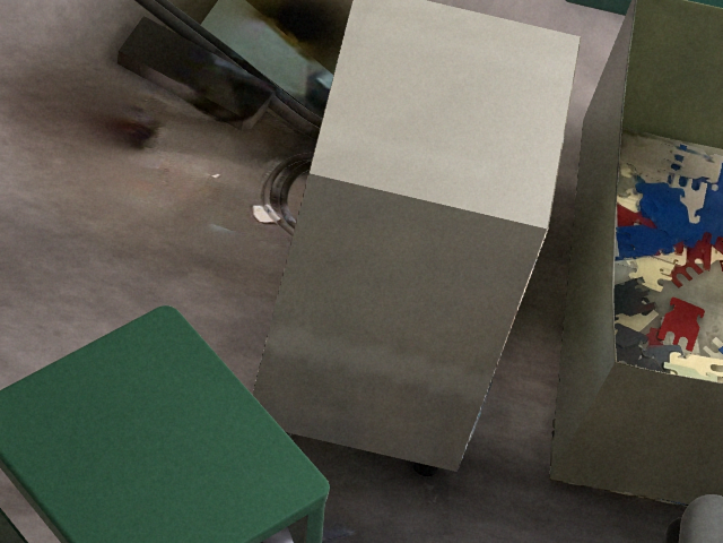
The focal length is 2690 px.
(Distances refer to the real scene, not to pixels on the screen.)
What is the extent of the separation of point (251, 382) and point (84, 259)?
1.042ft

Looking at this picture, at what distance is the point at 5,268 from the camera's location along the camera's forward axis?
390.9 cm

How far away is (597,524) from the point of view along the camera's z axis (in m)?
3.799

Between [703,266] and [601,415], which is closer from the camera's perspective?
[601,415]

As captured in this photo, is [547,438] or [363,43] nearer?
[363,43]

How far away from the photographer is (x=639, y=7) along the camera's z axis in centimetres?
391.9

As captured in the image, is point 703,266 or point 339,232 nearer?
point 339,232

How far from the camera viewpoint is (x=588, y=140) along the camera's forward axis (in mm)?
4056

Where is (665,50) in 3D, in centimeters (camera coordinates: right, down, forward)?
(45.1, -32.7, 399.1)

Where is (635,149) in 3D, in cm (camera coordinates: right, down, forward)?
(42.0, -18.6, 412.4)

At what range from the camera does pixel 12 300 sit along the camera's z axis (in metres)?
3.876

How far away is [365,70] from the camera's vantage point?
3.426 m

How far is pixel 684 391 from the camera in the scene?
3565 mm

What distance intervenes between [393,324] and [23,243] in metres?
0.703

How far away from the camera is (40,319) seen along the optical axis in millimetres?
3862

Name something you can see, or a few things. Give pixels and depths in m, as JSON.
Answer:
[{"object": "beige plate", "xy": [642, 160], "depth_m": 4.116}, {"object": "dark rectangular block", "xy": [194, 82], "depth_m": 4.152}, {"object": "olive bin", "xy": [681, 420], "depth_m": 3.625}, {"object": "cream plate", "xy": [644, 320], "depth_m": 3.962}, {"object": "grey cabinet", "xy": [368, 371], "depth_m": 3.588}, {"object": "blue plate", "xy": [655, 236], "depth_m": 4.032}]

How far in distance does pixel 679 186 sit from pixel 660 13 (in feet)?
1.002

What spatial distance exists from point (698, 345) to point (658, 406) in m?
0.374
